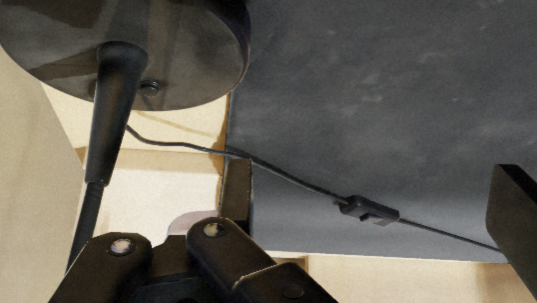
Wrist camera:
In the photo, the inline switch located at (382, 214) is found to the right of the gripper.
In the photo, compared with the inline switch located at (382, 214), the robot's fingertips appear higher.
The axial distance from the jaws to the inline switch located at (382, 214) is 24 cm.
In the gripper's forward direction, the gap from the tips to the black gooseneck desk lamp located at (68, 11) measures 8 cm.
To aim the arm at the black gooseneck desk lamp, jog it 12 cm left and 4 cm up.
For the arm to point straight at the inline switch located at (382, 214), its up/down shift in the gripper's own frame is 15 cm down.
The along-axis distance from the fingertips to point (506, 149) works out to 20 cm.
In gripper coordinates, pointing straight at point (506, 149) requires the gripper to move down.
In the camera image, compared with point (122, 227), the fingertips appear higher.
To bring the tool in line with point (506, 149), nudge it right.
